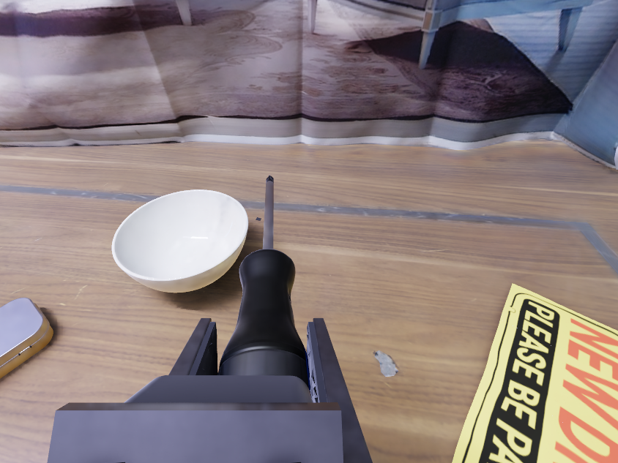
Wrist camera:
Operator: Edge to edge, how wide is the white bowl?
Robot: 13.8 cm
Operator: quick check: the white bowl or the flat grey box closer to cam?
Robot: The flat grey box
